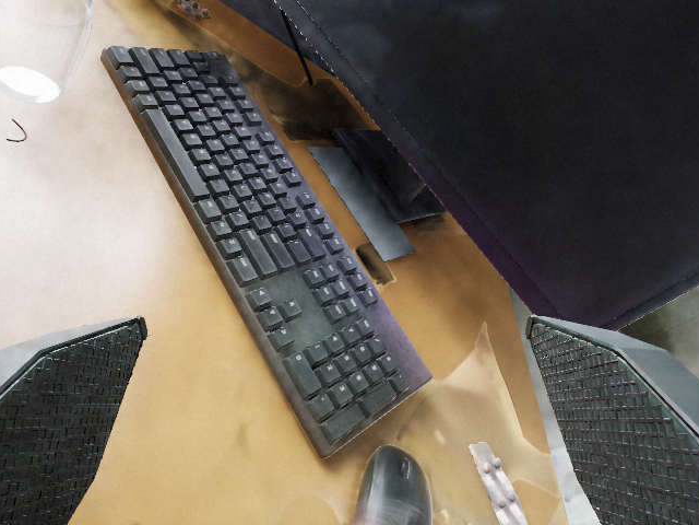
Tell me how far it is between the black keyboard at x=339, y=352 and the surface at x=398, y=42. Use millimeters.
302 mm
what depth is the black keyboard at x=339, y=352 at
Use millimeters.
356 mm
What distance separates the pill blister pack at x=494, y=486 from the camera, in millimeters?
395 mm
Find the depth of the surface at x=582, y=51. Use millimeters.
346 mm
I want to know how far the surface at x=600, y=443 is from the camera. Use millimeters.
67 mm
